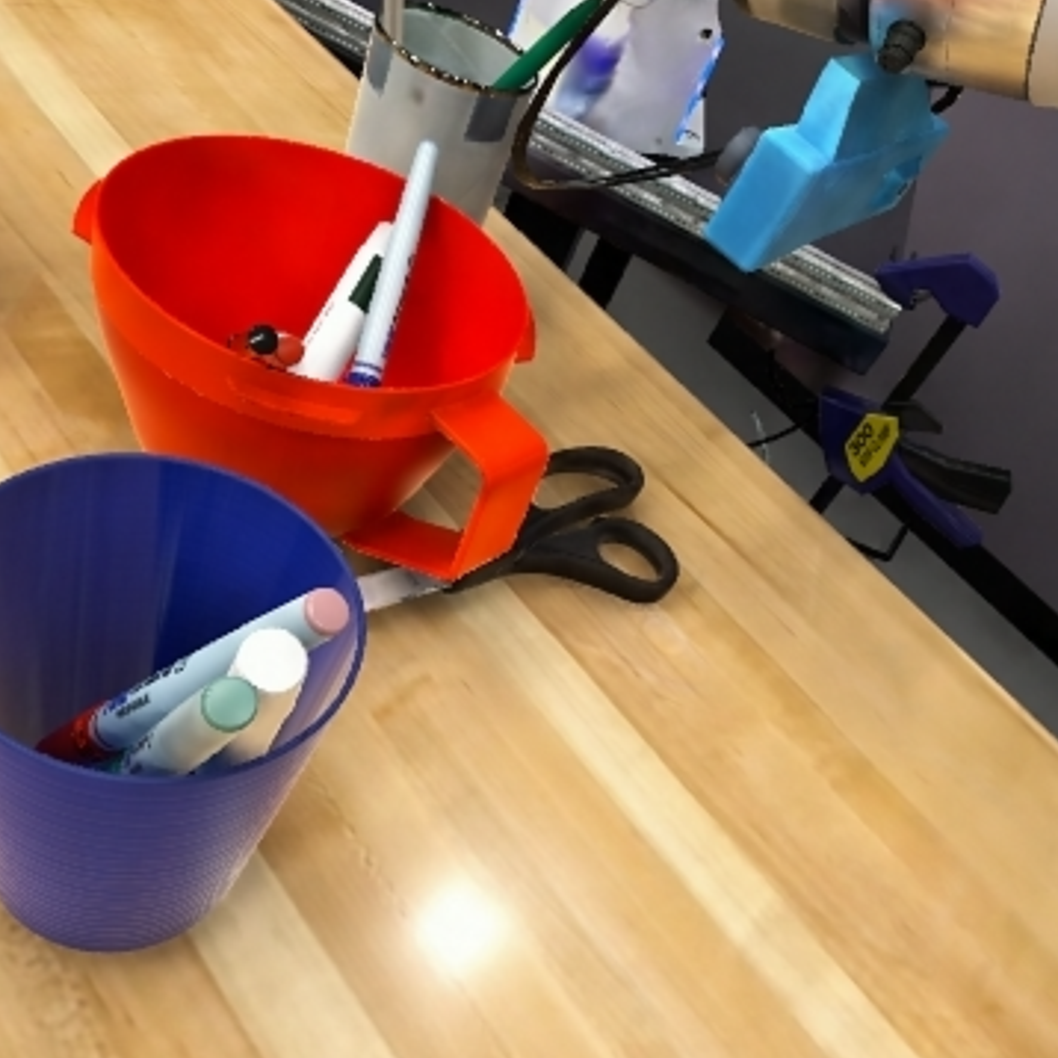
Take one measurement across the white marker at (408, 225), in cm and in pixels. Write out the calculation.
Real size ≈ 8.8 cm
Edge pixels: (366, 374), (432, 142)
Size in the image = sqrt((432 - 366)^2 + (374 - 142)^2) = 241 px
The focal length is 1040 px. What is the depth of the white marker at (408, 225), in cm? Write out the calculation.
Distance from the camera = focal length * real size / size in the image = 1040 * 8.8 / 241 = 38.0 cm
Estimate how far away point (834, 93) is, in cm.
31.1
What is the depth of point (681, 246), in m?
0.740
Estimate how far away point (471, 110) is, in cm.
42.4
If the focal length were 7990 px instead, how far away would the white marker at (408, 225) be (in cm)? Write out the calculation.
Distance from the camera = focal length * real size / size in the image = 7990 * 8.8 / 241 = 291.8 cm
